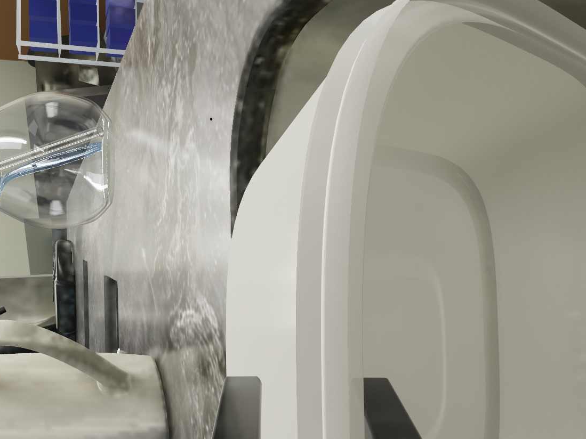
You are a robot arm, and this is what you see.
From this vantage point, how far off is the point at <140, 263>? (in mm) 398
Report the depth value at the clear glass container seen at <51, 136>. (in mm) 492
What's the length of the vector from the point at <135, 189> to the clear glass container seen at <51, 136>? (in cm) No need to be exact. 13
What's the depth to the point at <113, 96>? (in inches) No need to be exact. 21
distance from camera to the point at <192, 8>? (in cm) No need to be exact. 25
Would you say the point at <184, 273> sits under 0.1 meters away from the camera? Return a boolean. false
